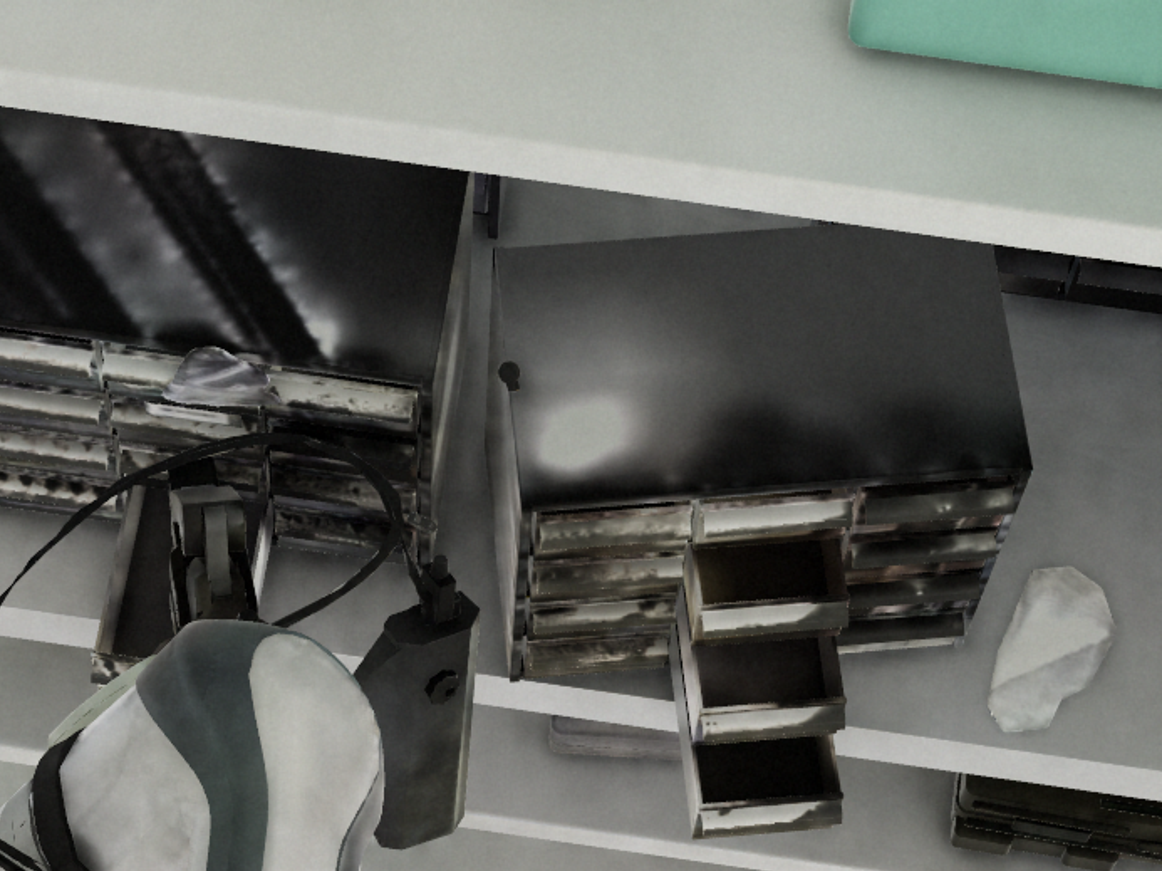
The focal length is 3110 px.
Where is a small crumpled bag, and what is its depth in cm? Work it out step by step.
Pixel: (1057, 658)
Opposite edges: (1004, 635), (1094, 673)
Size in pixels = √((1094 − 1004)² + (673 − 635)²) = 98 px
Actual size ≈ 4.7 cm
Depth = focal length × actual size ÷ size in pixels = 3110 × 4.7 ÷ 98 = 149.2 cm
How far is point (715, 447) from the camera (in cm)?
133.2
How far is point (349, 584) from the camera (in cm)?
125.9
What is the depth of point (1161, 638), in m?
1.51
